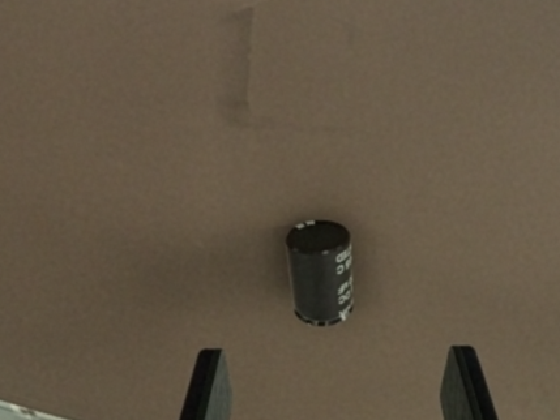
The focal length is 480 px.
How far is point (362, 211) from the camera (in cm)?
23.1
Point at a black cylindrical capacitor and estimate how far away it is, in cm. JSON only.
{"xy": [319, 292], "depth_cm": 21.9}
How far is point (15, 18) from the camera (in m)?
0.173
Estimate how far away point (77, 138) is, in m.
0.209
